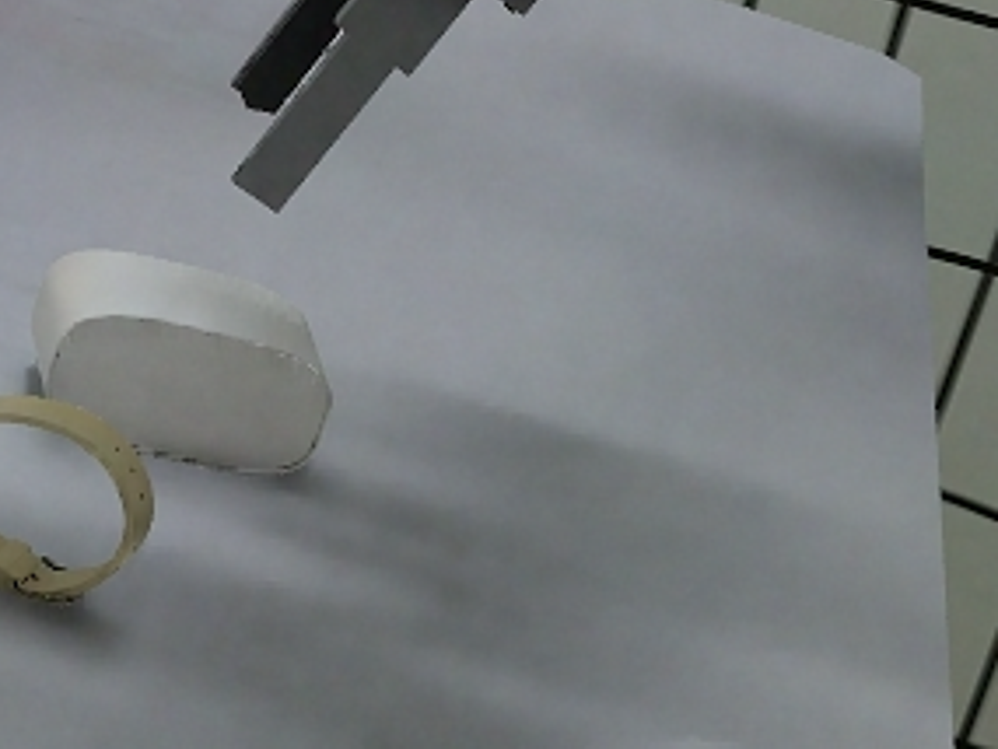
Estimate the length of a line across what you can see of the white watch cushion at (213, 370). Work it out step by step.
Real size ≈ 7.6 cm
Edges: (31, 328), (331, 398)
Size in pixels = √((331 - 31)² + (398 - 328)²) = 308 px
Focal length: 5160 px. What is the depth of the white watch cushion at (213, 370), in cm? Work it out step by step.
Depth = focal length × real size / size in pixels = 5160 × 7.6 / 308 = 127.3 cm
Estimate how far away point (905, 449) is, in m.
1.413
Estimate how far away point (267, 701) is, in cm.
114.0
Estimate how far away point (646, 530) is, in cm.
130.2
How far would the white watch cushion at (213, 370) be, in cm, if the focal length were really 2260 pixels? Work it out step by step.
Depth = focal length × real size / size in pixels = 2260 × 7.6 / 308 = 55.8 cm
